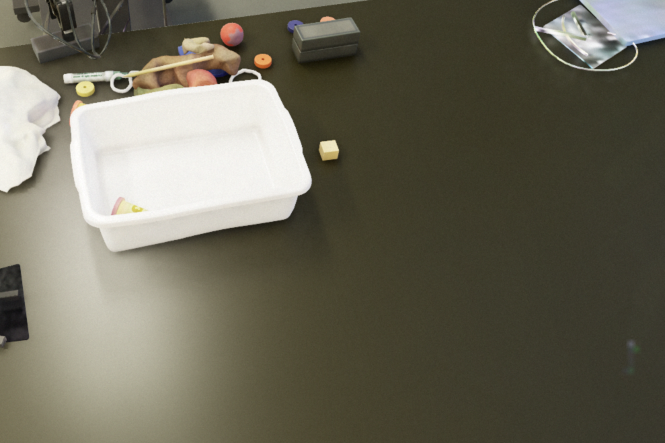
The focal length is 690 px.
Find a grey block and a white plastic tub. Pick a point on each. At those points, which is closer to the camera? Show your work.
Grey block: at (329, 51), depth ≈ 142.5 cm
White plastic tub: at (221, 180), depth ≈ 121.6 cm
Compare the depths: 121.6 < 142.5
Closer: white plastic tub
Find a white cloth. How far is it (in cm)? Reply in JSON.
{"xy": [10, 132], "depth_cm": 121.9}
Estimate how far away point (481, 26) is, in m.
1.53
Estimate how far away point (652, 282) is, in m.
1.11
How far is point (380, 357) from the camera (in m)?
1.01
